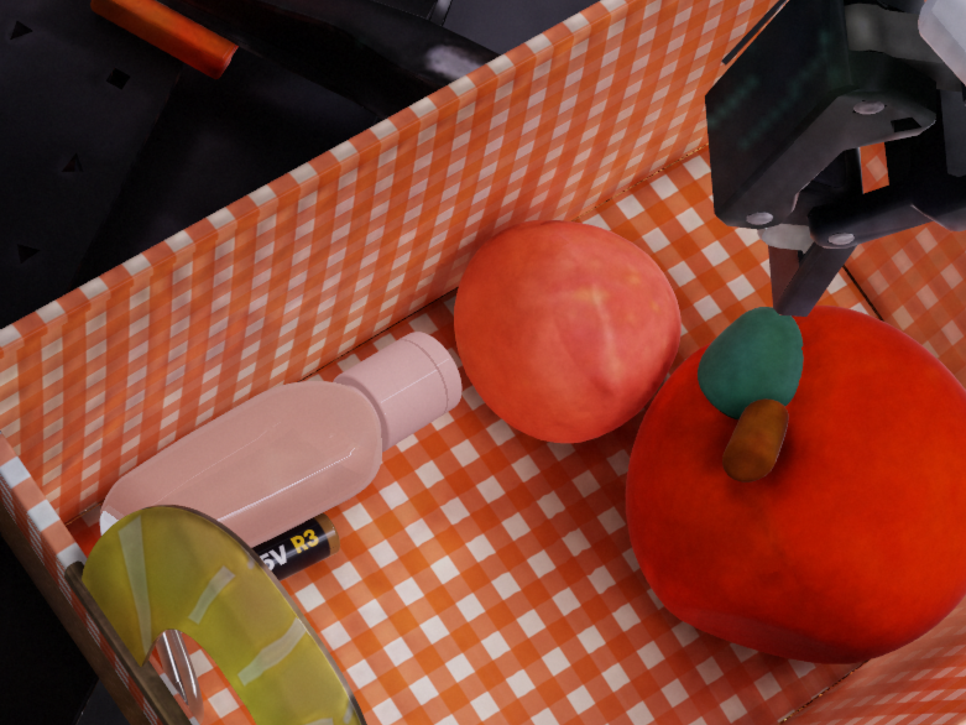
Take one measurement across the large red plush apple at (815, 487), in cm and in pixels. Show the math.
Actual span ≈ 8.1 cm
Edges: (761, 651), (873, 316)
Apparent span = √((873 − 761)² + (651 − 316)²) = 353 px
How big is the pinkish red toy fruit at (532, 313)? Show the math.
Actual span ≈ 5.2 cm
Edges: (461, 278), (662, 379)
Apparent span = √((662 − 461)² + (379 − 278)²) = 225 px
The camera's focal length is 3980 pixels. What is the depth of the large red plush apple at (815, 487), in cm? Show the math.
Distance = focal length × actual span / apparent span = 3980 × 8.1 / 353 = 91.3 cm
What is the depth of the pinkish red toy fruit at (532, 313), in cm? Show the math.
Distance = focal length × actual span / apparent span = 3980 × 5.2 / 225 = 92.0 cm
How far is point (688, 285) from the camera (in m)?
0.966
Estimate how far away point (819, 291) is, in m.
0.777
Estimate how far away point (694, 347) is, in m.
0.960
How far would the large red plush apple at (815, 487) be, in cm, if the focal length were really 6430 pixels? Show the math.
Distance = focal length × actual span / apparent span = 6430 × 8.1 / 353 = 147.5 cm
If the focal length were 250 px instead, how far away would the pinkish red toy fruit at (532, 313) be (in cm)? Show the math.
Distance = focal length × actual span / apparent span = 250 × 5.2 / 225 = 5.8 cm
